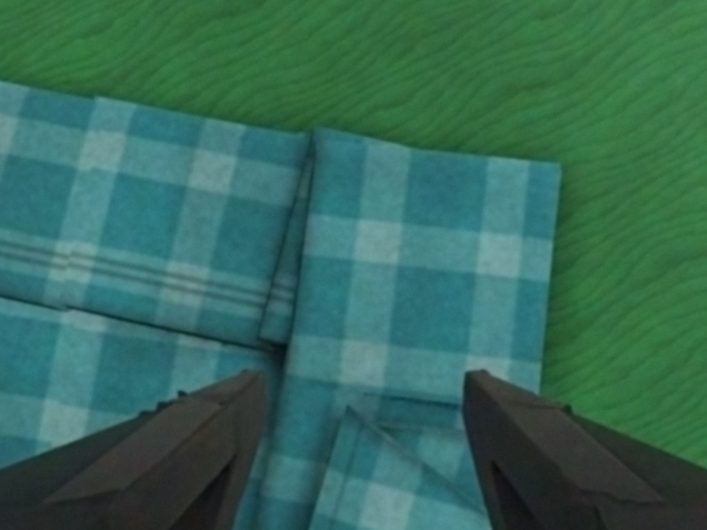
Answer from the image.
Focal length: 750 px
Along the camera's viewing axis, the point at (x=442, y=417) is 24.1 centimeters out.
The point at (x=330, y=223) lies at a distance from the point at (x=546, y=202) of about 7.1 centimeters.
The camera's distance to the point at (x=415, y=101) comes out to 26.8 centimeters.
The distance separating the point at (x=415, y=101) and the point at (x=307, y=363) is roughly 10.1 centimeters.
The depth of the point at (x=330, y=223) is 24.8 centimeters.
In camera coordinates, the point at (x=23, y=129) has a depth of 27.3 centimeters.
As far as I can tell, the point at (x=307, y=363) is 24.2 centimeters from the camera.
The z-distance from the camera to the point at (x=546, y=202) is 24.4 centimeters.
